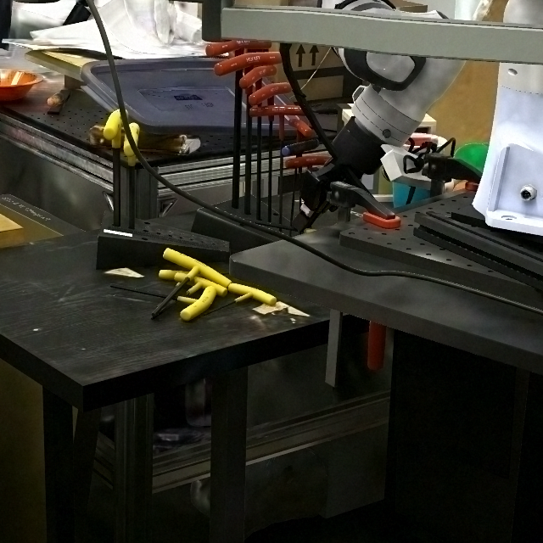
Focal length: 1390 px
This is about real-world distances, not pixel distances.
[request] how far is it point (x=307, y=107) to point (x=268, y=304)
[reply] About 0.27 m.
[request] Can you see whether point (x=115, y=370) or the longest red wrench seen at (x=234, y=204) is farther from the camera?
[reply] The longest red wrench seen at (x=234, y=204).
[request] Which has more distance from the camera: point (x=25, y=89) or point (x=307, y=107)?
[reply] Point (x=25, y=89).
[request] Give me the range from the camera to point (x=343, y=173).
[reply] About 1.94 m.
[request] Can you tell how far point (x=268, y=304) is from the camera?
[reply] About 1.87 m.
